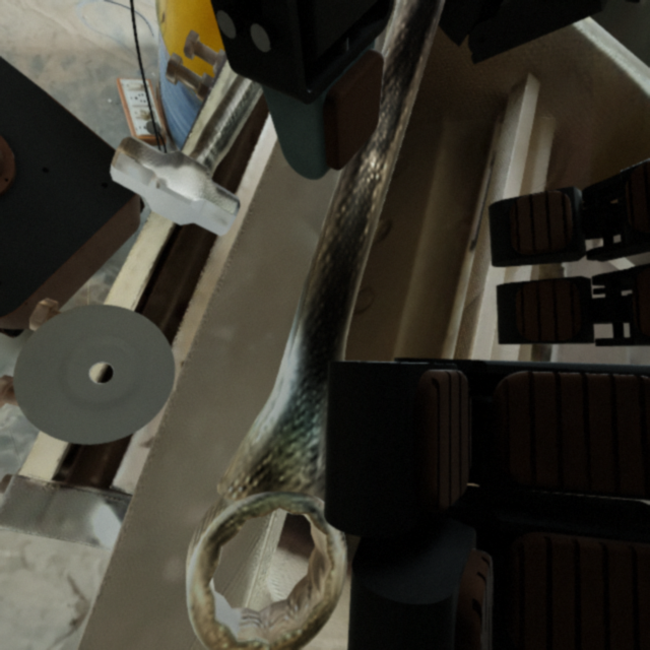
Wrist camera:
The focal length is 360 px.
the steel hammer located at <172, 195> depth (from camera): 28.4 centimeters
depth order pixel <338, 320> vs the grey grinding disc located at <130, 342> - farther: The grey grinding disc located at <130, 342>
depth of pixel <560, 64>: 39.1 centimeters
